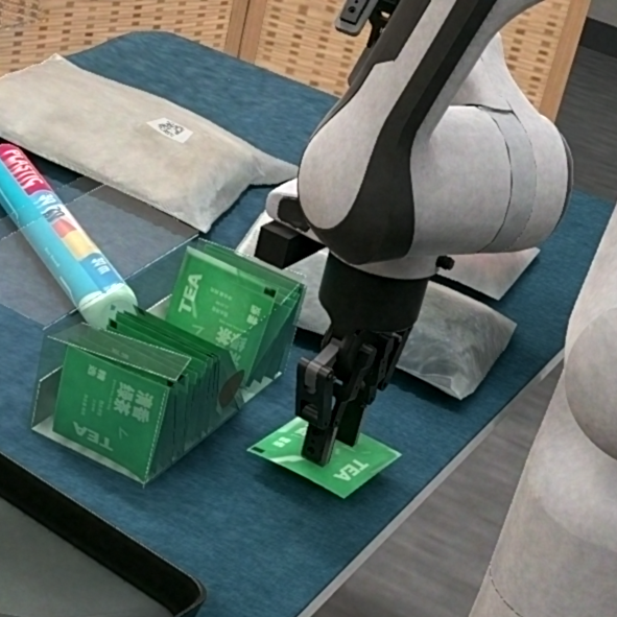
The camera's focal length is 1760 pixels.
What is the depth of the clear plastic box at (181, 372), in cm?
139.2
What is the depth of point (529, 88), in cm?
268.3
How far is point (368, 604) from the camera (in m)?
2.474
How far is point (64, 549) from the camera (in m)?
1.208
